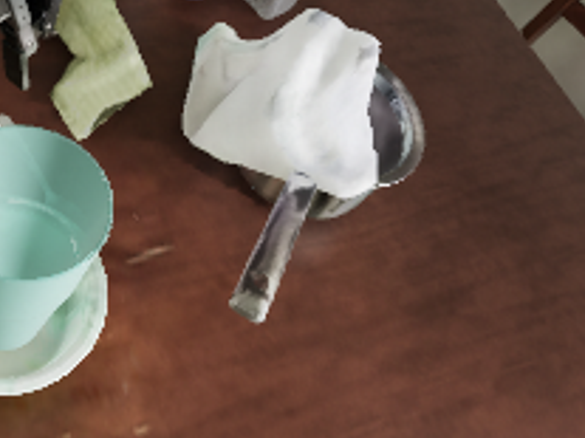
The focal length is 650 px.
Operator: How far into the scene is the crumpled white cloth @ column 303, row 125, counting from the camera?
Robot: 49.6cm
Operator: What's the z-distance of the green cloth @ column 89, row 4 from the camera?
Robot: 53.6cm
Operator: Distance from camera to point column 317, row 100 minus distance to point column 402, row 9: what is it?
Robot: -30.4cm
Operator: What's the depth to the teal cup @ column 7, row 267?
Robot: 41.9cm
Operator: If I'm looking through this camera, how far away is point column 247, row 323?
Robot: 51.2cm
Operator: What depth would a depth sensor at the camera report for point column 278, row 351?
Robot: 51.3cm
